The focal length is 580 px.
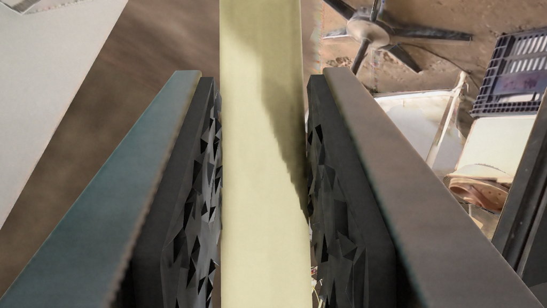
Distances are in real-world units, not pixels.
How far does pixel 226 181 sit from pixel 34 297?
0.05 m

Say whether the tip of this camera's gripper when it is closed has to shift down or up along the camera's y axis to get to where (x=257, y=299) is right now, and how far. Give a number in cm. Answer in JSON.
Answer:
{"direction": "down", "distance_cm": 2.2}

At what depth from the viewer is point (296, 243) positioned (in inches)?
3.35

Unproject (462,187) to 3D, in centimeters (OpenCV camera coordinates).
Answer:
(55.2, 9.9, 170.6)

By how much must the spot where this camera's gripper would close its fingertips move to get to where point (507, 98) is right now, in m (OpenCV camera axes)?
(0.688, -0.162, 1.619)

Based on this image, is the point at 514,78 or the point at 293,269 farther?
the point at 514,78

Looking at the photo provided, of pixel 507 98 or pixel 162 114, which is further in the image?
pixel 507 98

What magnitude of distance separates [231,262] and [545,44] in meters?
1.83

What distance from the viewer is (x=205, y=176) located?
67mm

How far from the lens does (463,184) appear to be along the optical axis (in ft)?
5.58

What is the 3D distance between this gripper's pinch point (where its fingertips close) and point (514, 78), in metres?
1.80

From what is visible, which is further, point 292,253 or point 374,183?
point 292,253

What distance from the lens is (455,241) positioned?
1.59 inches

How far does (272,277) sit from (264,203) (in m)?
0.01

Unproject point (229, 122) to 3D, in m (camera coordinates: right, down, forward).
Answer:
(-0.007, -0.005, 0.089)

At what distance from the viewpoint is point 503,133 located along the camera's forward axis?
1.65 m

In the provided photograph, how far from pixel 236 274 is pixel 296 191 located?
1.5cm

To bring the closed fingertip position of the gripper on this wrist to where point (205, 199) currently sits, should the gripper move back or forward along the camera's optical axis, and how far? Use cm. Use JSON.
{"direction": "back", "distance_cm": 2.5}

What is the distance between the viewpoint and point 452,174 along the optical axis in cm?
161.5

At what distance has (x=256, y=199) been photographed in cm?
8.6

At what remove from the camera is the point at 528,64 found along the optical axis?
5.614 ft

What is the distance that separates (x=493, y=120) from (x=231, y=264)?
1748mm

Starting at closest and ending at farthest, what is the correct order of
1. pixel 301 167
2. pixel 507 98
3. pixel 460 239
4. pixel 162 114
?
pixel 460 239, pixel 162 114, pixel 301 167, pixel 507 98

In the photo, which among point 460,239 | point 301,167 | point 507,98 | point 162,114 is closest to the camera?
point 460,239

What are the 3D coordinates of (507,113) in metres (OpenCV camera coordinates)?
(0.675, -0.116, 1.686)

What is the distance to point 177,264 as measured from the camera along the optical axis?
44 millimetres
